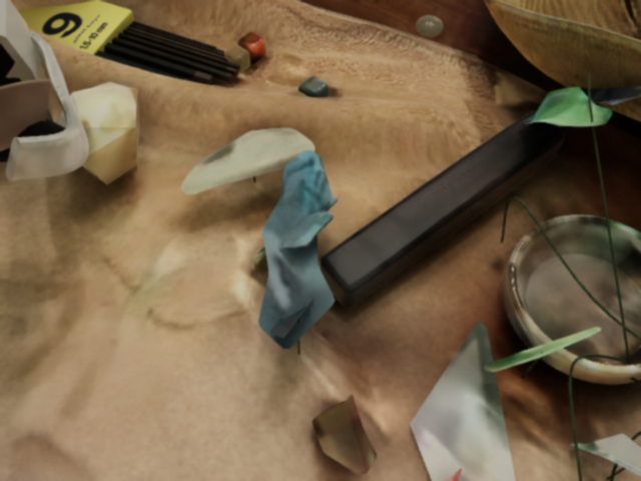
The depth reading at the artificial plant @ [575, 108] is 298 mm.
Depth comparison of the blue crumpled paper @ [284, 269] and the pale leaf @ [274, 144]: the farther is the pale leaf.
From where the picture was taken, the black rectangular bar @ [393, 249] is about 294 mm away.
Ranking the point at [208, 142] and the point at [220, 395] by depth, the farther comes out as the point at [208, 142].
